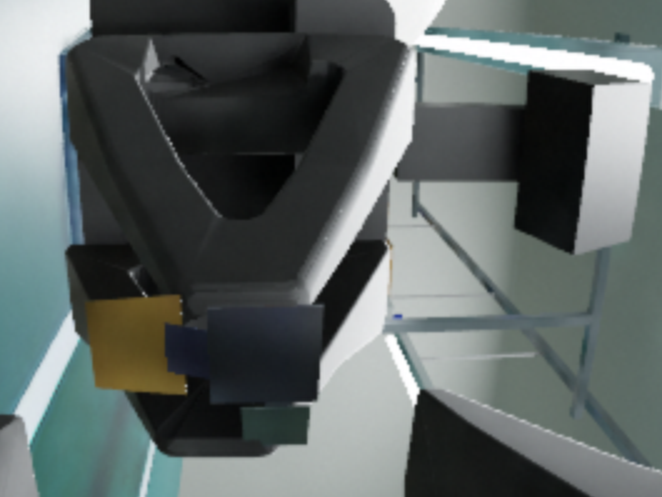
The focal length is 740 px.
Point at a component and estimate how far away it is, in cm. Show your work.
Pixel: (138, 338)
Edge pixels: (92, 362), (319, 377)
Span in the image = √((319 − 92)² + (377 − 362)²) = 227 px
Actual span ≈ 2.6 cm
Distance = focal length × actual span / span in the image = 740 × 2.6 / 227 = 8.5 cm
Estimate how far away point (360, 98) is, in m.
0.118
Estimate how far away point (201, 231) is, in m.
0.088
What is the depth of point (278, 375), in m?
0.082
